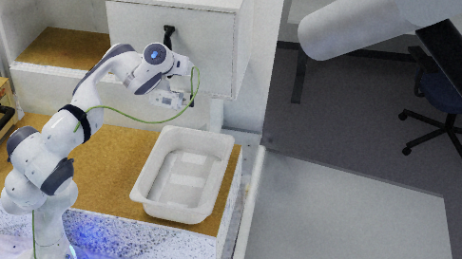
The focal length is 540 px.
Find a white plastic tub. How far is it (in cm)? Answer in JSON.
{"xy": [173, 187], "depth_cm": 200.7}
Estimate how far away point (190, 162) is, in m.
2.11
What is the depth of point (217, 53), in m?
1.97
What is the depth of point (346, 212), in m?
2.13
